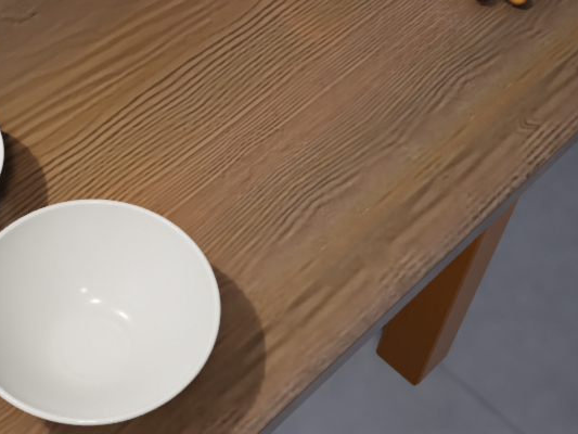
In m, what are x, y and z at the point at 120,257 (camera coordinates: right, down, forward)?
(-0.102, 0.025, 0.769)

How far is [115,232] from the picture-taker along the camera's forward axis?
30.04 inches

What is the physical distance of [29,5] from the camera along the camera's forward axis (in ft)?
2.997

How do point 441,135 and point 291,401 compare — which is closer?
point 291,401

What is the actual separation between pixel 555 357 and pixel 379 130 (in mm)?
846

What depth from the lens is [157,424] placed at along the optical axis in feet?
2.446

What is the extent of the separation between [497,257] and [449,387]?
0.215 metres

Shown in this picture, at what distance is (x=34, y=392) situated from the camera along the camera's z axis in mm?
717

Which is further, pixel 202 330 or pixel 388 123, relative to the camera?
pixel 388 123

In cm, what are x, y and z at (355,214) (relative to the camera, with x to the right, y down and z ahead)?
(4.4, -0.2, 84.4)

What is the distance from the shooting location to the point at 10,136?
848 mm

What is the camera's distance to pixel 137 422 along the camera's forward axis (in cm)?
74.5

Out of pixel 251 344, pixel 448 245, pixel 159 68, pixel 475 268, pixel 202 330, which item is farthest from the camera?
pixel 475 268

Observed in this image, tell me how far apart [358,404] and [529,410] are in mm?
219

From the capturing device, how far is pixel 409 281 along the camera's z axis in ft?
2.690

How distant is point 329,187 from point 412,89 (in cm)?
11.0

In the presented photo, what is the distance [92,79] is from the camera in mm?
883

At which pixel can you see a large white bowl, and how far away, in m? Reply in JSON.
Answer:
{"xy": [73, 357], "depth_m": 0.754}
